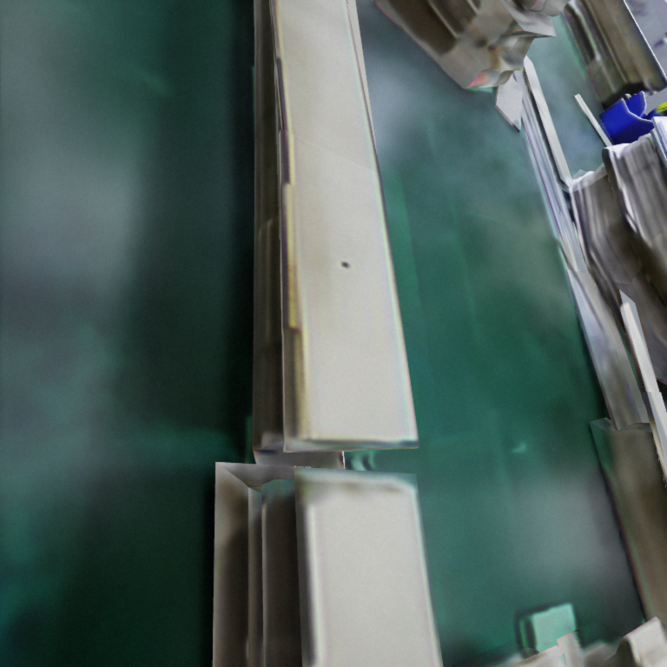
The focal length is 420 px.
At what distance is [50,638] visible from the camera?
13.3cm

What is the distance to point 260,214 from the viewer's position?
0.23 meters

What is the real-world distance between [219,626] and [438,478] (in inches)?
5.99

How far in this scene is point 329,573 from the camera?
117 millimetres

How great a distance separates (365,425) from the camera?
156 mm

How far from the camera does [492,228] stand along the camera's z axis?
42.4 cm

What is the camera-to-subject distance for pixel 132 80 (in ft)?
0.75

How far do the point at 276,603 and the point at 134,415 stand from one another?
9.3cm

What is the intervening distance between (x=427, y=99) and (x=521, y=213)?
0.17 metres

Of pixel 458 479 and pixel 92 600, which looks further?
pixel 458 479

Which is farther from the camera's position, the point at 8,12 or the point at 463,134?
the point at 463,134

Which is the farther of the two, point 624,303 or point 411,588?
point 624,303

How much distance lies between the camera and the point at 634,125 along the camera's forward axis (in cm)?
90.6

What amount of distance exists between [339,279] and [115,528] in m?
0.13

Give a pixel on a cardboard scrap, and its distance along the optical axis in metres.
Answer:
(512, 93), 0.612 metres

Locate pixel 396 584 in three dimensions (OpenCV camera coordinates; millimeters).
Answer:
(20, 78, 130)

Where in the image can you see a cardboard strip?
(633,494)

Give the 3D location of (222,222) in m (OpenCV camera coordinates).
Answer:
(-0.061, -0.061, 0.230)

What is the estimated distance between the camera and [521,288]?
16.31 inches
